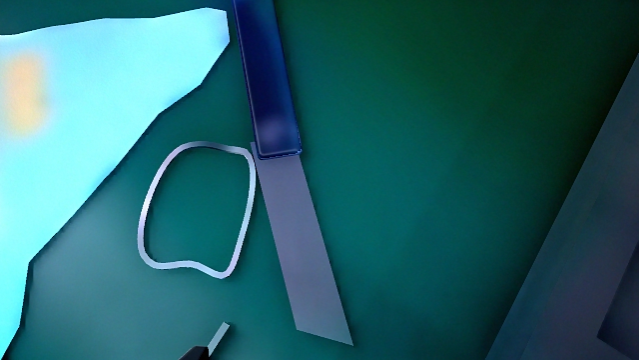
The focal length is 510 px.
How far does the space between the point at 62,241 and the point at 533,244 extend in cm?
15.7

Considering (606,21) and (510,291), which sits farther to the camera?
(606,21)

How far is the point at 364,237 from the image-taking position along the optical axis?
171 mm

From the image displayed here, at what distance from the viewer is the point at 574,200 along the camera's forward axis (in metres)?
0.148

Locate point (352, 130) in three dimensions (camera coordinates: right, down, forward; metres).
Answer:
(0.012, -0.018, 0.182)

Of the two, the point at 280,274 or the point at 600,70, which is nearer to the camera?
the point at 280,274

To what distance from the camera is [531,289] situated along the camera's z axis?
0.139 meters

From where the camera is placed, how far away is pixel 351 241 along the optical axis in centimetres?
17.0

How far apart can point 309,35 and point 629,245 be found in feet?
0.414

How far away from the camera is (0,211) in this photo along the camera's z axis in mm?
168

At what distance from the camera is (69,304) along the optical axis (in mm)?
162

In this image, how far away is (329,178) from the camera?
0.579ft

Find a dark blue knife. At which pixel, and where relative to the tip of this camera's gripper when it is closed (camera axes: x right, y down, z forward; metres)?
(299,250), offset (-0.006, -0.018, 0.059)

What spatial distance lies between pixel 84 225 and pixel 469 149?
0.135 m

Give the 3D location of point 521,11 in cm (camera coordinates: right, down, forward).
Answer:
(7.9, -6.6, 19.9)

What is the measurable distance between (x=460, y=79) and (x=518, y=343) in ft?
0.328

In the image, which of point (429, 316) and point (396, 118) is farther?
point (396, 118)

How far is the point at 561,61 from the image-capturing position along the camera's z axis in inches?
7.58
